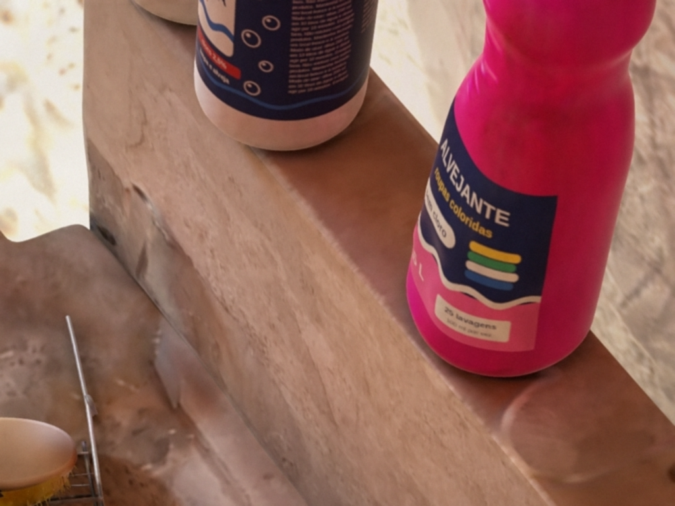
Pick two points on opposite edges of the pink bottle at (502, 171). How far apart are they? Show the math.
True size ~ 10.0 cm
Edge pixels: (435, 156), (621, 200)
Size in pixels = sqrt((621 - 435)**2 + (200 - 156)**2) = 191 px
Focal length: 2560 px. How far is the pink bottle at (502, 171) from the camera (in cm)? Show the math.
Depth = focal length * true size / size in pixels = 2560 * 10.0 / 191 = 134.0 cm
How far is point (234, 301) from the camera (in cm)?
165.0
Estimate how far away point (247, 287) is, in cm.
161.9
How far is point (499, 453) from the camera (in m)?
1.388
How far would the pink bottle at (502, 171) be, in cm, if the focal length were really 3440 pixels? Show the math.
Depth = focal length * true size / size in pixels = 3440 * 10.0 / 191 = 180.1 cm
